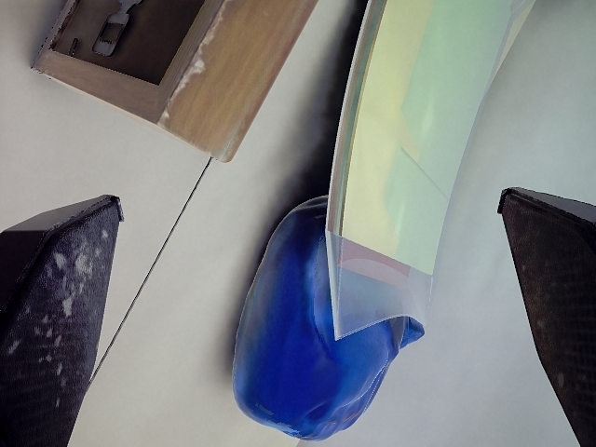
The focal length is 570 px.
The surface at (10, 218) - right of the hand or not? No.
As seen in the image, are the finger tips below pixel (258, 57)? Yes.
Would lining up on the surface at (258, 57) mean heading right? No.
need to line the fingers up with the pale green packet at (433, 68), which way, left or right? Right.
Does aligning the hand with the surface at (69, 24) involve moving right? No.
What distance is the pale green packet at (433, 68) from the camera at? 42.8 centimetres.
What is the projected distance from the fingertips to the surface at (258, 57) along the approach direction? 5.3 centimetres.
